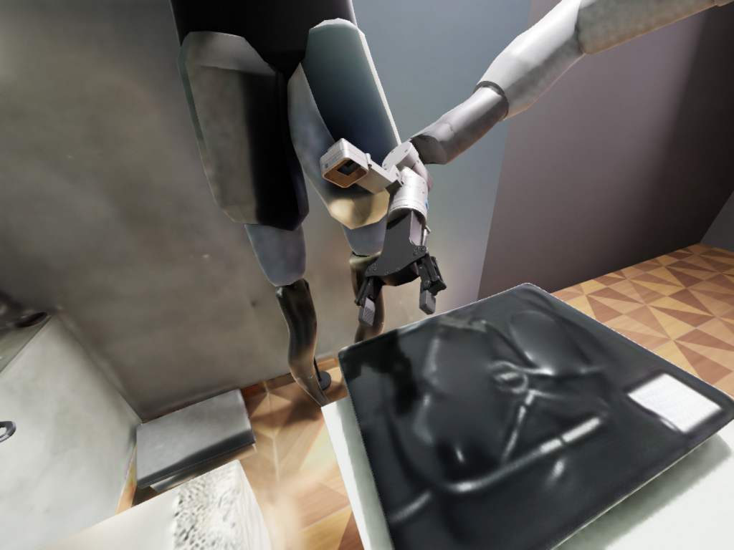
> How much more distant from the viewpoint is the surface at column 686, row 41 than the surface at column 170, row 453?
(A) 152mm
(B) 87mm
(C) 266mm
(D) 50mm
C
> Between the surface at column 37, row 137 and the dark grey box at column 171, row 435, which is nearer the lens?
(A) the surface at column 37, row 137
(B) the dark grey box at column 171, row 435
A
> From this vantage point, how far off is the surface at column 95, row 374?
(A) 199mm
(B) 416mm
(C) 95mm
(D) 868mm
D
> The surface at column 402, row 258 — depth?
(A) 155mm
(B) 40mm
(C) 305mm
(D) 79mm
C
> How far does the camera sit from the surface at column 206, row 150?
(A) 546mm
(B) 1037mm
A
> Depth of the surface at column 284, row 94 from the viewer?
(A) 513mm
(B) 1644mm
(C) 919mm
A
